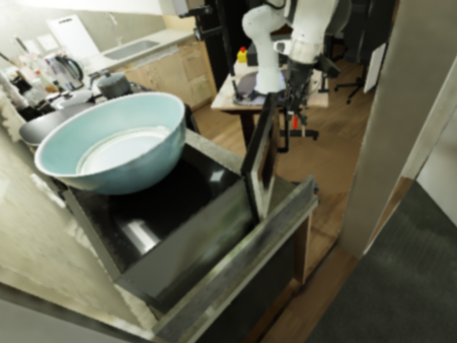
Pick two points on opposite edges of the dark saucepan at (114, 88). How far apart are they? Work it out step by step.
True size ≈ 18.3 cm
Edges: (101, 94), (129, 83)
Size in the image = √((129 - 101)² + (94 - 83)²) = 30 px
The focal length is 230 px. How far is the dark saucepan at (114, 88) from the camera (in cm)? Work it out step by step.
Distance from the camera = focal length · true size / size in the image = 230 · 18.3 / 30 = 140.3 cm
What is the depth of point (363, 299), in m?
1.339
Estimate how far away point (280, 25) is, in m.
1.121
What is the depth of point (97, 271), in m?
0.475
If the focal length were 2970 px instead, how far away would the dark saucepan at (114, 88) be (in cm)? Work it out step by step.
Distance from the camera = focal length · true size / size in the image = 2970 · 18.3 / 30 = 1811.7 cm
